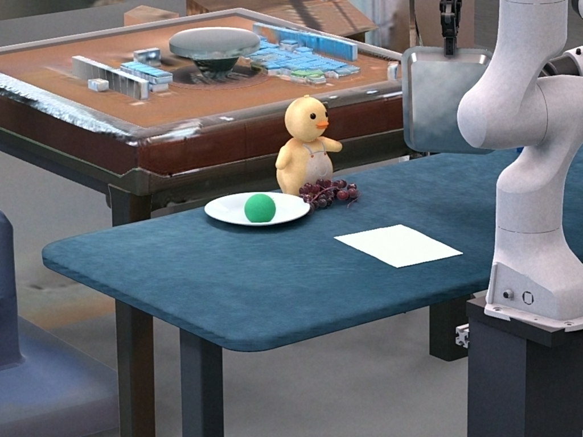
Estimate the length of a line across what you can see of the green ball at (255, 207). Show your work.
True span ≈ 6.0 cm
Edges: (244, 207), (276, 207)
Apparent span = 276 - 244 = 32 px
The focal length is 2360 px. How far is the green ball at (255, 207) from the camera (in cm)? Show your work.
Depth = focal length * true span / apparent span = 2360 * 6.0 / 32 = 442.5 cm
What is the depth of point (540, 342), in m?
3.856
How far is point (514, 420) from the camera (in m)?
3.965
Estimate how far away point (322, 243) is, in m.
4.369
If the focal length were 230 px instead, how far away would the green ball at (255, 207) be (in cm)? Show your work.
Depth = focal length * true span / apparent span = 230 * 6.0 / 32 = 43.1 cm
